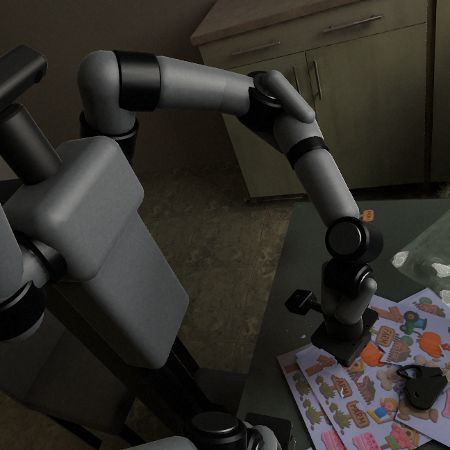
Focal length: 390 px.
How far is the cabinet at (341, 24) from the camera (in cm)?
144.1
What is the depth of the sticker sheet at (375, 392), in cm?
66.4
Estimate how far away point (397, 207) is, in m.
0.938
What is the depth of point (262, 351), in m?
0.789
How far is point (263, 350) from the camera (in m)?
0.789
